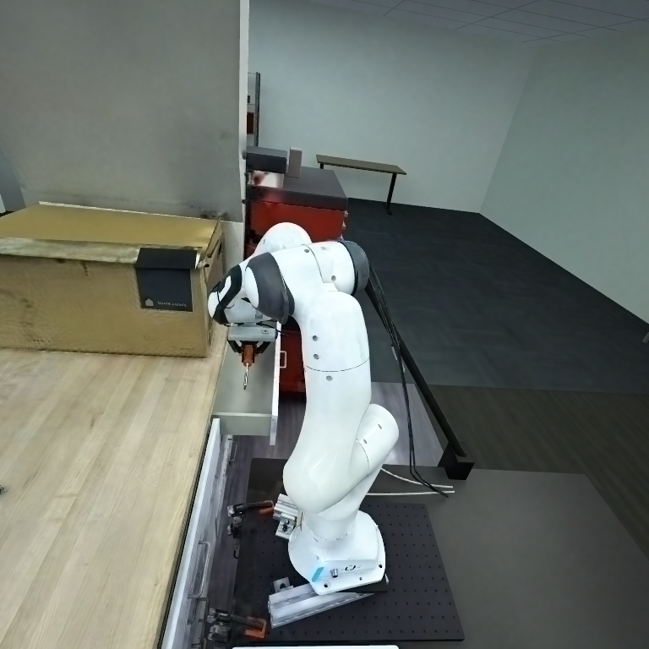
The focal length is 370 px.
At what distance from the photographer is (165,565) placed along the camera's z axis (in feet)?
2.342

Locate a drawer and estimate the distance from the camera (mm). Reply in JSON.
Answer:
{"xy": [187, 554], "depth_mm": 781}

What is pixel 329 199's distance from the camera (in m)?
1.614

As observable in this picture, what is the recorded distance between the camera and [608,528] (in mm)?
1074

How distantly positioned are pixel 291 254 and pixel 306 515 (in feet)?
1.701

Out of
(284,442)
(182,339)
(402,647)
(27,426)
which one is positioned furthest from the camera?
(284,442)

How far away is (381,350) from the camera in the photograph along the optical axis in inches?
116.02

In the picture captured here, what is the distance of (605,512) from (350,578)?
863mm

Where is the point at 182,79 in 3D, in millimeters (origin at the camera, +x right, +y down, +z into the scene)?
(-503, -873, 1307)

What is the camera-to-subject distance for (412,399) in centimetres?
250.2

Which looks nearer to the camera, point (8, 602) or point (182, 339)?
point (8, 602)

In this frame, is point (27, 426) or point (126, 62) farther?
point (126, 62)

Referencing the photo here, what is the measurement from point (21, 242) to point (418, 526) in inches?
53.39

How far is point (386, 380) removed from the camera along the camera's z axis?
103.62 inches

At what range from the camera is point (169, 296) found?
111.3 cm

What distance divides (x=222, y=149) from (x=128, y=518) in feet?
4.200

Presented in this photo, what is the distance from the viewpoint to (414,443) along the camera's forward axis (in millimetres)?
2176

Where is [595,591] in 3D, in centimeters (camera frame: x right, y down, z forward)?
(67.7, 66.7, 91.9)
